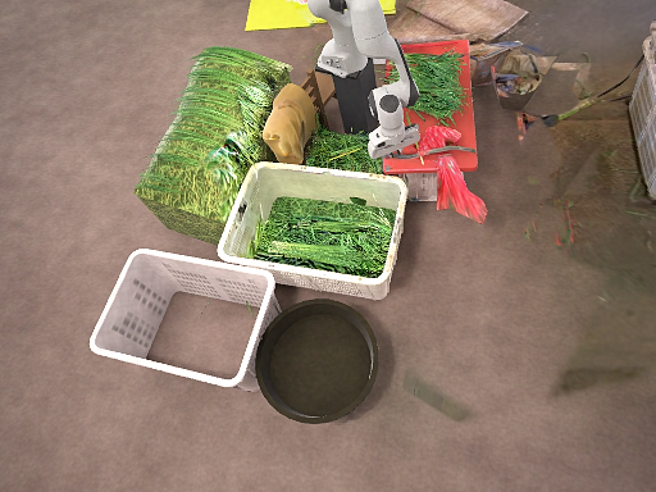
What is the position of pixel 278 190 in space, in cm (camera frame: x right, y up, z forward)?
(-22.3, 25.2, 227.6)

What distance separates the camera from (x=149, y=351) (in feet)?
7.27

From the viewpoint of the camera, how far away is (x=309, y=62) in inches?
113.74

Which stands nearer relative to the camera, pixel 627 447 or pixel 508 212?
pixel 627 447

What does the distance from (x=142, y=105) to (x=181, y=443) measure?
1944mm

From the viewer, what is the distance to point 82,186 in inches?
108.14

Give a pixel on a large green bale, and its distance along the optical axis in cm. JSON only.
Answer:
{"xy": [227, 92], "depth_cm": 223.4}

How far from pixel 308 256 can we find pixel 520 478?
3.670ft

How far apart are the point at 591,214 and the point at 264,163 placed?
141.3 cm

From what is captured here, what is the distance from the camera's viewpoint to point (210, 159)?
207.9 cm

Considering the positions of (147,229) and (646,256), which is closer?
(646,256)

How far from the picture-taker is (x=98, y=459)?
2.03m

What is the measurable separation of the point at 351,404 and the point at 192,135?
1.27 meters

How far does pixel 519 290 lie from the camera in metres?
2.06

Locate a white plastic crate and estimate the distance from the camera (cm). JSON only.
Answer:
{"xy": [246, 212], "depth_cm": 213.1}

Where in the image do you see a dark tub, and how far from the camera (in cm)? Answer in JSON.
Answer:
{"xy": [303, 359], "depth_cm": 190.9}

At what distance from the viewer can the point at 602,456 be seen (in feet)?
5.69

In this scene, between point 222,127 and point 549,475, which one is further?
point 222,127

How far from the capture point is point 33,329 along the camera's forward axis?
7.781ft

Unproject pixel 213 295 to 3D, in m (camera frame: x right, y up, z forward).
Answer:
(-0.514, -0.221, 2.257)
